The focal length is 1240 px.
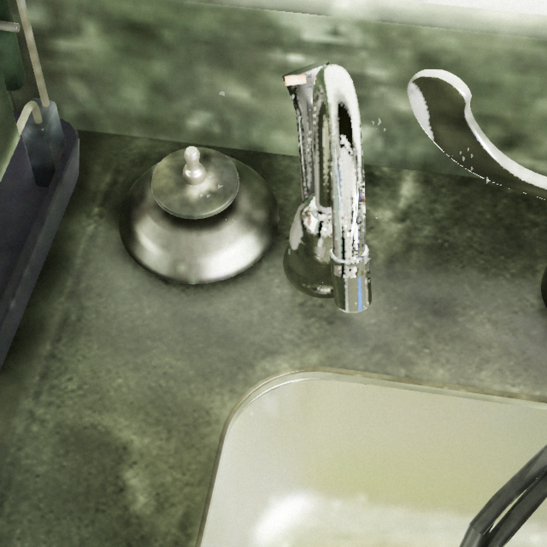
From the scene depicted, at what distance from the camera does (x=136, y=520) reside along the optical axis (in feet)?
1.745

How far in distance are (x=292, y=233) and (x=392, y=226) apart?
63mm

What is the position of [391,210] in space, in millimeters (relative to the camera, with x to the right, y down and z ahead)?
(60, -32, 626)

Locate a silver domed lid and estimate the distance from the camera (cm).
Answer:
(219,219), 59.7 cm

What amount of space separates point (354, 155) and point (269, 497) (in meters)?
0.279

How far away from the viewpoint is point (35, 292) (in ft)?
1.976

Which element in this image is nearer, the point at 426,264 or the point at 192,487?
the point at 192,487

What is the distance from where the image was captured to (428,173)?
64.0 centimetres

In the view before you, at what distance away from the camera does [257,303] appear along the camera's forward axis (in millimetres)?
595

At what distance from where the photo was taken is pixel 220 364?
57.6 centimetres

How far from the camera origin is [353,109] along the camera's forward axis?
1.462 ft

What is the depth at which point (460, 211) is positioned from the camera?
625 millimetres

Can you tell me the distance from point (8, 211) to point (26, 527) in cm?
17.1

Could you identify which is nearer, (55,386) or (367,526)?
(55,386)

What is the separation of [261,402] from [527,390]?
0.124 metres

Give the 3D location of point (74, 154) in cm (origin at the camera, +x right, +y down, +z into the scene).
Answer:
(-9.9, -6.0, 62.2)

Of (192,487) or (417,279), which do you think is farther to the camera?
(417,279)

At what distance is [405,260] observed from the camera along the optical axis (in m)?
0.608
